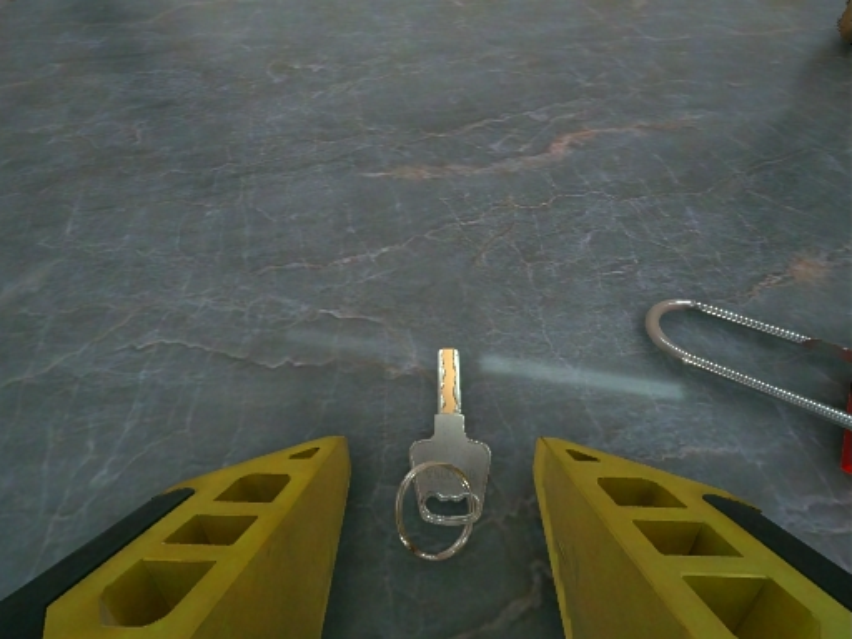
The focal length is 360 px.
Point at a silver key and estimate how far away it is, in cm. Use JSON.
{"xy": [440, 473], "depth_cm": 10.1}
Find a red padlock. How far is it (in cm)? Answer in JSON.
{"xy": [761, 386], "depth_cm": 10.2}
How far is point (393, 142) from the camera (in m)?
0.187
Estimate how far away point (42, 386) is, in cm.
11.9
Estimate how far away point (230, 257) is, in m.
0.148
